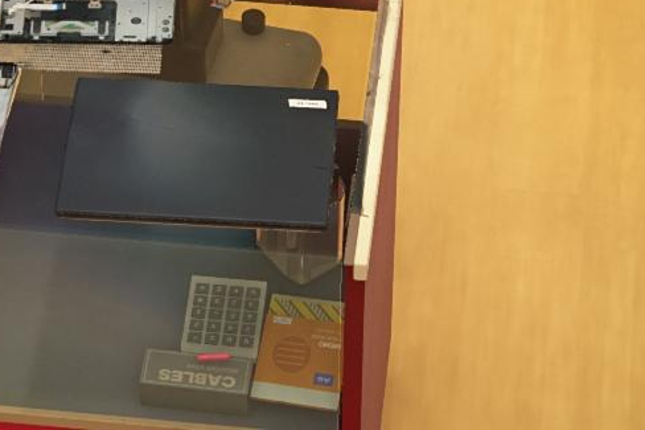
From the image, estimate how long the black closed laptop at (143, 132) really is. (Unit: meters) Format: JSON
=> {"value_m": 0.35}
